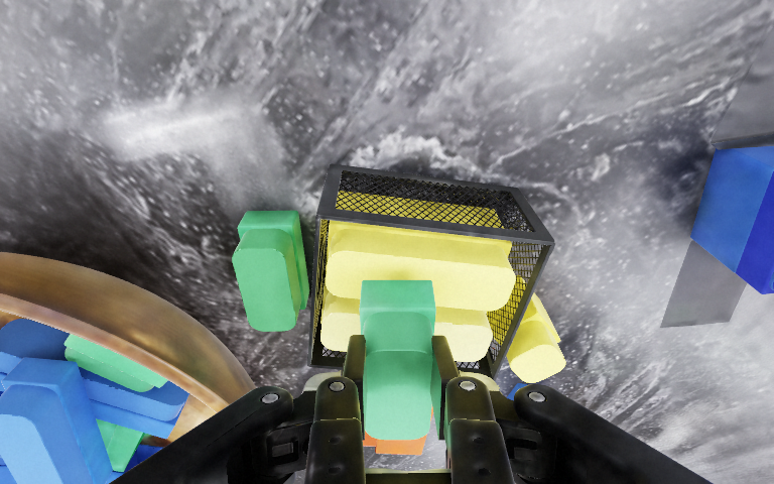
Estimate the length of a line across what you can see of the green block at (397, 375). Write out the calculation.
True span ≈ 7.1 cm
Endpoints: (397, 280), (397, 439)
Span in pixels = 439 - 280 = 159 px
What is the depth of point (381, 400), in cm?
16.5
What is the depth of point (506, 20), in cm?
19.0
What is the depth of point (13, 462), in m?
0.247
